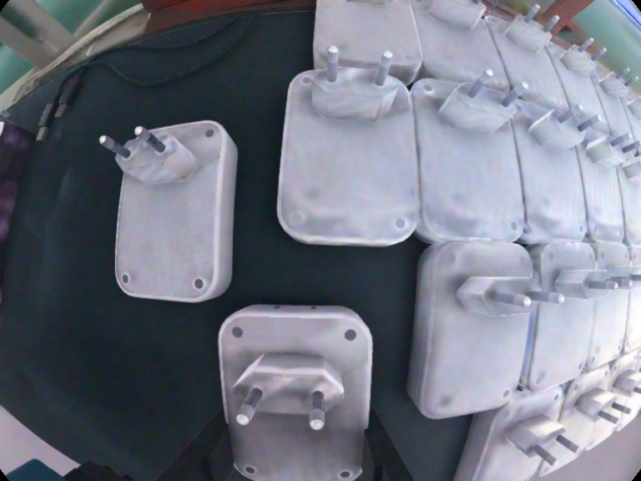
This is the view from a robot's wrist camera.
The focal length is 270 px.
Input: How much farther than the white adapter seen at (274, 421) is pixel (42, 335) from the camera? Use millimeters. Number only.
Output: 31
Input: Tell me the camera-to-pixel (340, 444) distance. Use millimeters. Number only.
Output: 89
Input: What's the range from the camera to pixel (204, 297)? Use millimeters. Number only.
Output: 105
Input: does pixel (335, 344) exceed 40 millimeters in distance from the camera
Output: yes
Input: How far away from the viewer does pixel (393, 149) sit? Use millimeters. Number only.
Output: 110
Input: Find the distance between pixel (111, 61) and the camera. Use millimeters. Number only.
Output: 143
